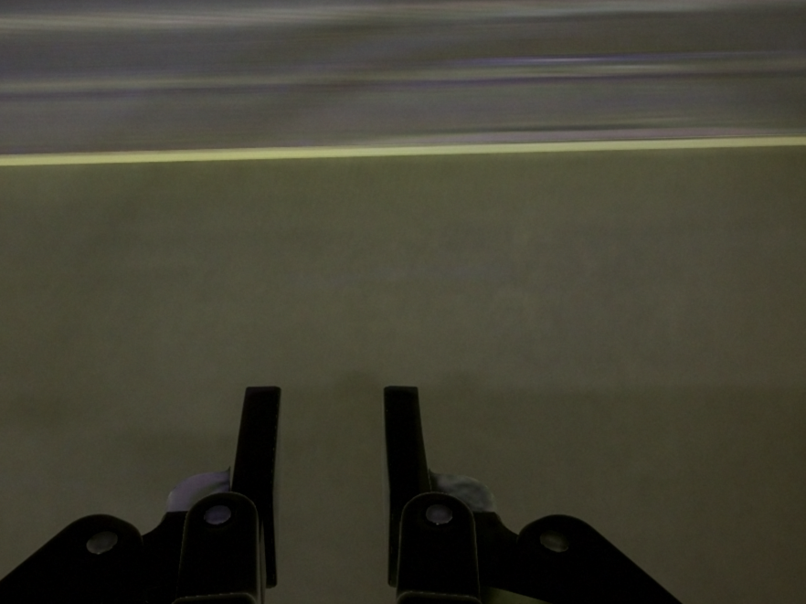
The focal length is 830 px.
Along the tool axis, pixel (678,533) sits beyond the tool tip by 6 cm.
The TCP must translate sideways to align with pixel (678,533), by 11 cm to the right.
